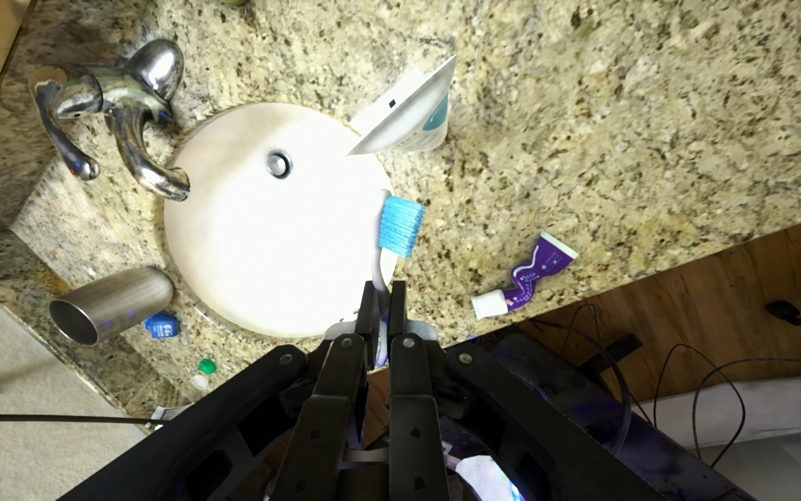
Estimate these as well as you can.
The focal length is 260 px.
Operator: how far is the metal tap near (144, 91) in front of gripper along the direction its pointing
(in m) Number only.
Robot: 0.240
Operator: how far is the tap near (58, 91) in front of gripper along the direction its pointing
(in m) Number only.
Robot: 0.169
Operator: how far is the purple tube near (549, 260) in front of gripper along the direction its pointing
(in m) Number only.
Robot: 0.151
Operator: Would the gripper have to move left or right to meet the tap near (58, 91)?
Robot: left
Operator: Up or down in the image to point at the metal tap near (144, 91)?
Robot: up
Operator: Work out how far left or right the purple tube near (549, 260) is from the claw. (in m) Number only. Use signs: + is right.
Robot: 0.180
